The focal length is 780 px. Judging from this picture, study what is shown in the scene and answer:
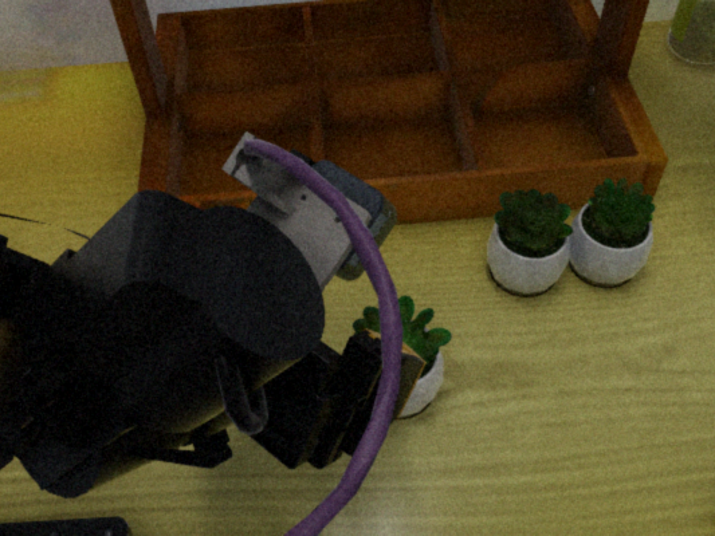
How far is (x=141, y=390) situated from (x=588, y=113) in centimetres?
56.4

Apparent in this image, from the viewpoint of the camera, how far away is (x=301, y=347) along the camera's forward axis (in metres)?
0.25

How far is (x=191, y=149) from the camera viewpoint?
27.19 inches

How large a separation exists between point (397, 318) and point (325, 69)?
21.87 inches

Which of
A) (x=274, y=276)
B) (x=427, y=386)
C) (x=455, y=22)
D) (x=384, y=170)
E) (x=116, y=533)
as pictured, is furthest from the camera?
(x=455, y=22)

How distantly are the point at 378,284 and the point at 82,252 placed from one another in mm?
97

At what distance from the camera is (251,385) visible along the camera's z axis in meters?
0.25

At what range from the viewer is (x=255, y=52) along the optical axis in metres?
0.78

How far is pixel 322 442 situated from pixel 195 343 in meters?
0.15

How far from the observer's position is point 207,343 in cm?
22.9

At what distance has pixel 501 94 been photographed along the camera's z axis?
0.70m

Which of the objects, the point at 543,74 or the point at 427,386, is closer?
the point at 427,386

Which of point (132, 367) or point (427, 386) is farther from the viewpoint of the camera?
point (427, 386)

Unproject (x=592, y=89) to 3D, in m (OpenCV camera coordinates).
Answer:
(0.208, -0.159, 0.692)

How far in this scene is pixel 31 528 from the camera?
46.3cm

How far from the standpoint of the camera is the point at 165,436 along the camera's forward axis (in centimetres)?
29.4

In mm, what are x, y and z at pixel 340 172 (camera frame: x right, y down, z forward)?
(-8, -43, 347)
